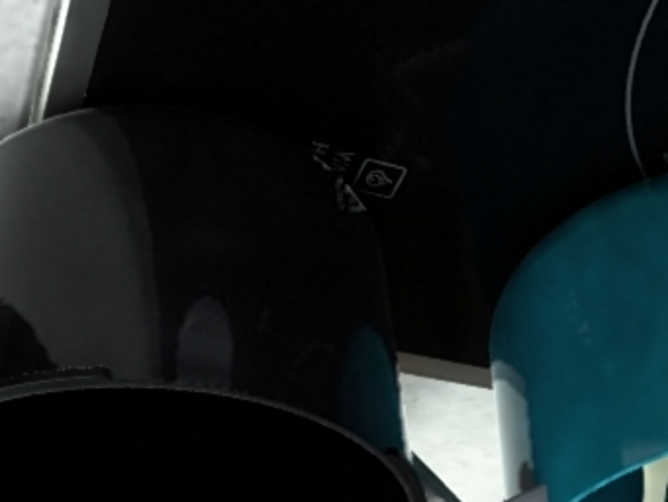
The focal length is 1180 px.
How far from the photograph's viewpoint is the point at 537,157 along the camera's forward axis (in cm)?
27.9

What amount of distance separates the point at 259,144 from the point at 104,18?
3.9 centimetres

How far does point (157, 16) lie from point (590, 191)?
11.1cm

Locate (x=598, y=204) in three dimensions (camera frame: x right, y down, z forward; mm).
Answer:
(63, -11, 278)

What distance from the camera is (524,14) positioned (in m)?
0.25

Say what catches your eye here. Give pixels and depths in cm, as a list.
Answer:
- black pot (226,424): 32.5 cm

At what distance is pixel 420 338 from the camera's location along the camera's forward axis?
33.1 cm

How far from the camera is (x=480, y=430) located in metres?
0.38

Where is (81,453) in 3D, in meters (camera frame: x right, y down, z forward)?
(-0.066, 0.054, 0.313)

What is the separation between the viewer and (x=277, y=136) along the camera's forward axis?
26.3 centimetres

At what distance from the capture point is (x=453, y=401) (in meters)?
0.36

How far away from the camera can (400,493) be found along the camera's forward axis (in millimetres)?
262

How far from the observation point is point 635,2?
0.809ft
